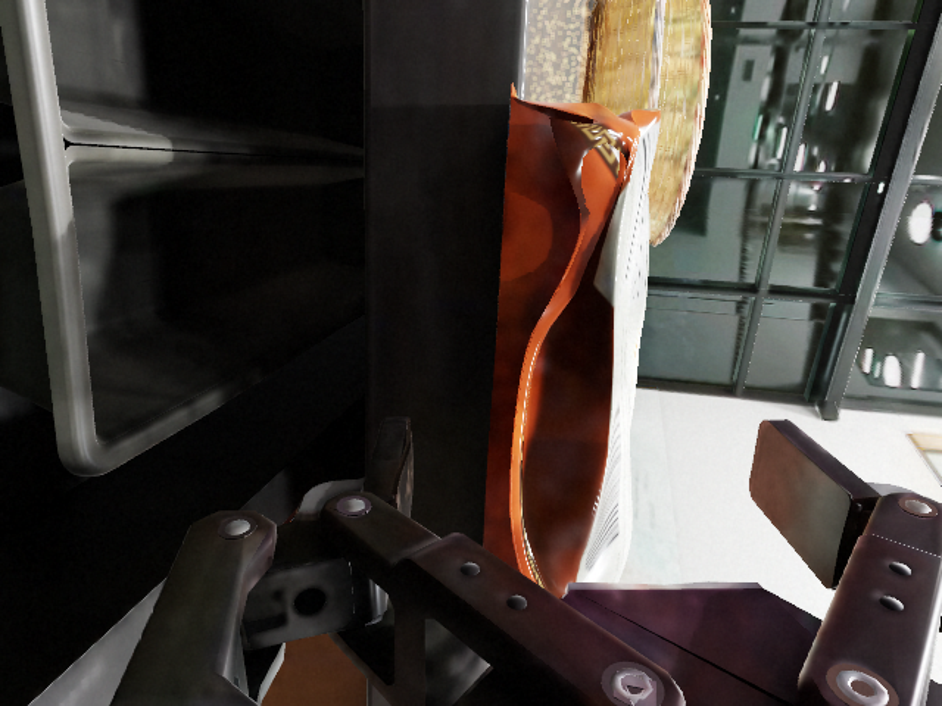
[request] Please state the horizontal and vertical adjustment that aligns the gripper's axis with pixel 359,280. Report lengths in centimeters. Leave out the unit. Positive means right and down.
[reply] [-7.8, -0.5]
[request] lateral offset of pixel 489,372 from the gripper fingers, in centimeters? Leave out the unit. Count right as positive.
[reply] -2.3
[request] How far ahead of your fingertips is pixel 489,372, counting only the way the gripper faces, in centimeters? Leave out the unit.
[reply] 1.2
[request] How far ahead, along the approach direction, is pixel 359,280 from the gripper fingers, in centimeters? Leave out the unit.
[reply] 15.8
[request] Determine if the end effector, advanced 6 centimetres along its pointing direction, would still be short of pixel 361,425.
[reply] yep
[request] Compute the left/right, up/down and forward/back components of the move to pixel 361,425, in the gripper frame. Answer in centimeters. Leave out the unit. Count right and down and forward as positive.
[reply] [-7.2, 4.5, 9.7]
